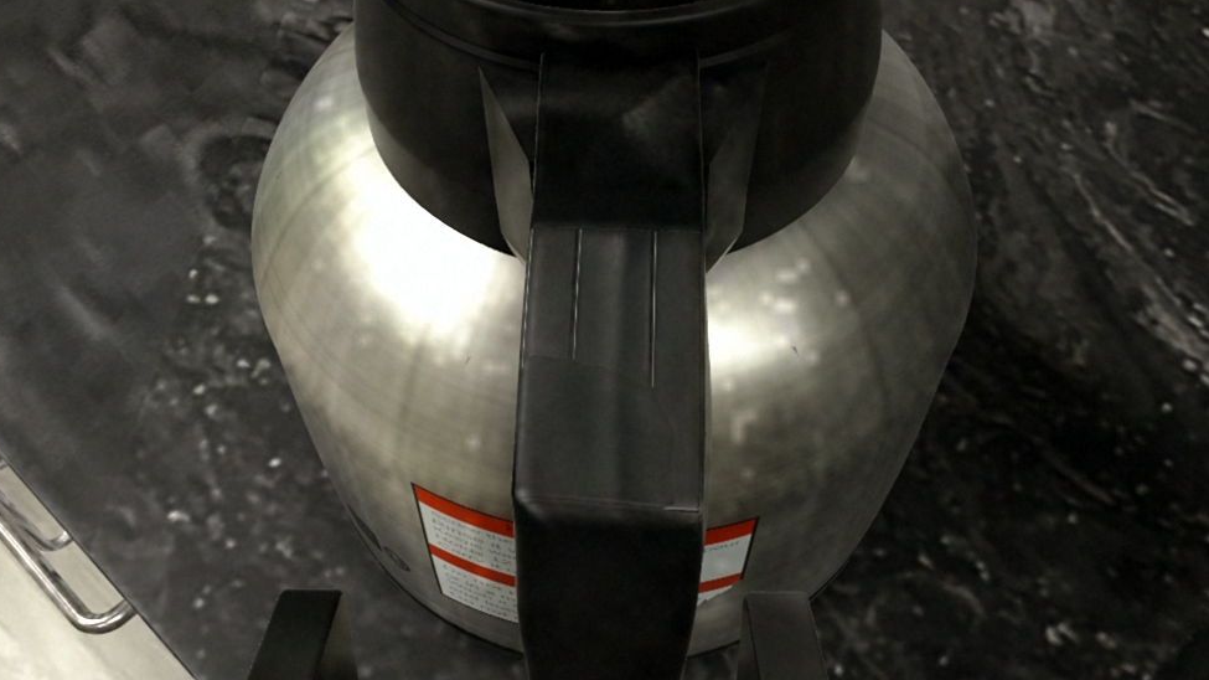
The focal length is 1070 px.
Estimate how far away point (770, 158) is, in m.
0.177
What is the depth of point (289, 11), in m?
0.422
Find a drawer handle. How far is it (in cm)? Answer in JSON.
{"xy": [114, 621], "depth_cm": 40.8}
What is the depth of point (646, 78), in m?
0.155
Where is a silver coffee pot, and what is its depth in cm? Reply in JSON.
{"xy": [517, 276], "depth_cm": 19.0}
